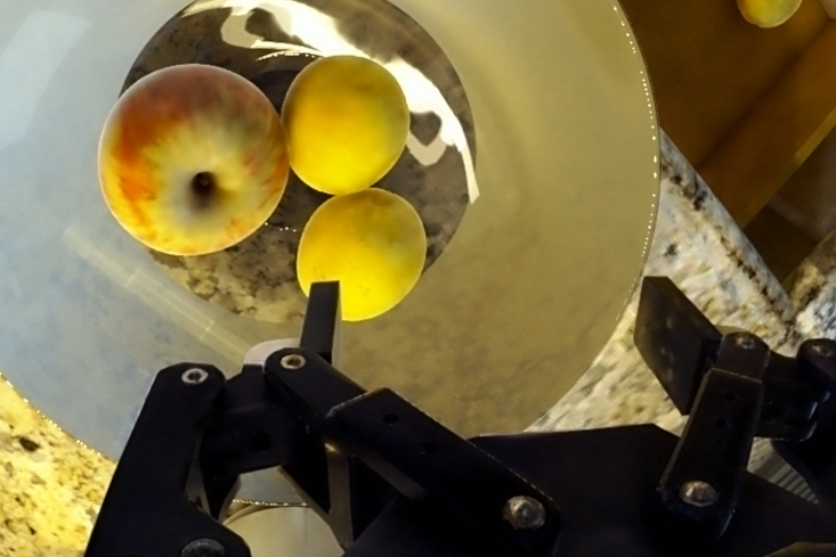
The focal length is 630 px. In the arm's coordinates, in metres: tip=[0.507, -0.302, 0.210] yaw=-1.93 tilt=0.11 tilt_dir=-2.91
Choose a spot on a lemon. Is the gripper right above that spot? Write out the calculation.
Lemon: pixel (365, 223)
Where the gripper would land: (422, 146)
Gap right in the image ≈ -0.030 m
Gap up in the image ≈ -0.020 m
Image right, in the arm's axes = (cos(yaw), sin(yaw)) = (cos(-1.93), sin(-1.93)) = (-0.352, -0.936)
Image up, in the arm's axes = (-sin(yaw), cos(yaw)) = (0.936, -0.352)
Move = gap right × image right + gap up × image up = -0.030 × (-0.352, -0.936) + (-0.020) × (0.936, -0.352) = (-0.008, 0.035) m
New position = tip + move = (0.507, -0.302) + (-0.008, 0.035) = (0.499, -0.267) m
Length of the move = √((-0.008)² + 0.035²) = 0.036 m
Lined up (within 0.02 m)? 0.036 ≥ 0.02, so no
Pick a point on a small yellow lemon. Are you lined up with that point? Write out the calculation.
Small yellow lemon: pixel (322, 128)
Where the gripper would land: (422, 146)
Gap right in the image ≈ -0.047 m
Gap up in the image ≈ 0.023 m
Image right, in the arm's axes = (cos(yaw), sin(yaw)) = (cos(-1.93), sin(-1.93)) = (-0.352, -0.936)
Image up, in the arm's axes = (-sin(yaw), cos(yaw)) = (0.936, -0.352)
Move = gap right × image right + gap up × image up = -0.047 × (-0.352, -0.936) + 0.023 × (0.936, -0.352) = (0.038, 0.036) m
New position = tip + move = (0.507, -0.302) + (0.038, 0.036) = (0.545, -0.266) m
Length of the move = √(0.038² + 0.036²) = 0.052 m
Lined up (within 0.02 m)? 0.052 ≥ 0.02, so no
